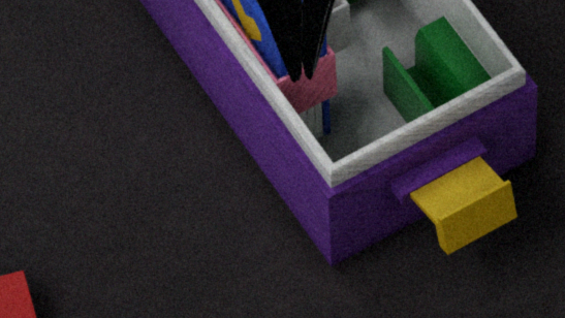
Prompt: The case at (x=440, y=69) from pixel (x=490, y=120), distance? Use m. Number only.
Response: 0.05

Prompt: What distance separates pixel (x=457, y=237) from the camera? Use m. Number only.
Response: 1.89

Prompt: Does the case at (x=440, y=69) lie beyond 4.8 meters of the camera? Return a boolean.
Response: false

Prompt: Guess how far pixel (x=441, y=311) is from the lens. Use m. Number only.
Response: 1.92

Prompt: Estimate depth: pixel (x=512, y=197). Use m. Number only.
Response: 1.90

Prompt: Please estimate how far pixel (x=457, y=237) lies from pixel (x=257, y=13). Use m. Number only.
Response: 0.13

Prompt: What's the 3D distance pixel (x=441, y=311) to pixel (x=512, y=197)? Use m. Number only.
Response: 0.06

